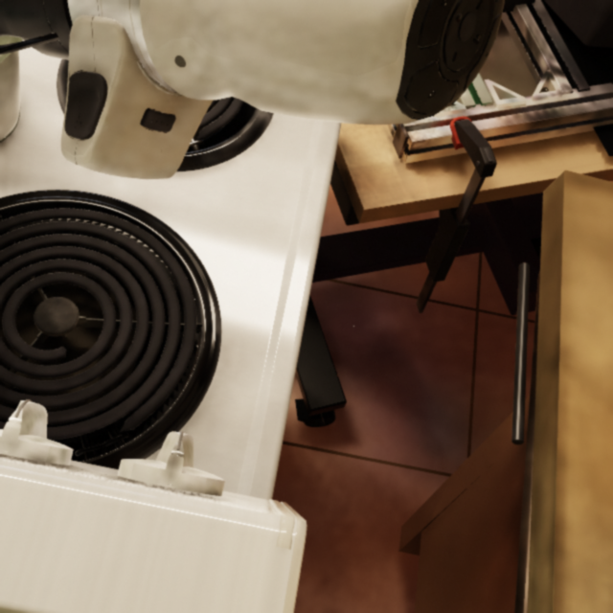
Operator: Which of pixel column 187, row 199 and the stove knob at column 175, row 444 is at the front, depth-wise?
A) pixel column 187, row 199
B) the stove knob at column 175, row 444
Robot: B) the stove knob at column 175, row 444
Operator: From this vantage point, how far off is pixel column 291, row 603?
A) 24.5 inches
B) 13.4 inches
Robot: B) 13.4 inches
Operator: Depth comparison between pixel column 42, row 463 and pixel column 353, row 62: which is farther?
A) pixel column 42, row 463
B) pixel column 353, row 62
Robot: A) pixel column 42, row 463
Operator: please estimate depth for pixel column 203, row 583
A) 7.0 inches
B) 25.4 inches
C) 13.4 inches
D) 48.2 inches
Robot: C) 13.4 inches
